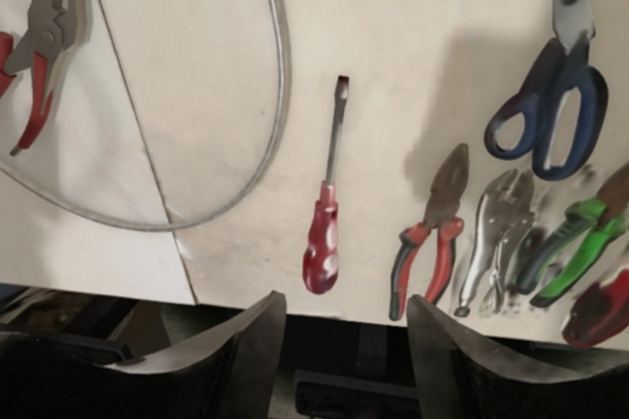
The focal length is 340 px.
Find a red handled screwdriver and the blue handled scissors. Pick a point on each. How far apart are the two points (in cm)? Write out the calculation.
Red handled screwdriver: pixel (326, 213), depth ≈ 29.6 cm
Blue handled scissors: pixel (554, 70), depth ≈ 22.5 cm
Offset across the image ≈ 18.0 cm
Depth offset = 29.6 − 22.5 = 7.1 cm
Total distance = √(offset across the image² + depth offset²) = √(18.0² + 7.1²) = 19.3 cm
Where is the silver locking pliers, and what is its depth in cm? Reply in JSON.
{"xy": [511, 221], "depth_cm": 29.1}
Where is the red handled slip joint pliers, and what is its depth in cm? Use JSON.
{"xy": [43, 23], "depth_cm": 25.2}
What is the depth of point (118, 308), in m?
0.587
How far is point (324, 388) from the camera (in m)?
0.451
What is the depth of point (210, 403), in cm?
7.8
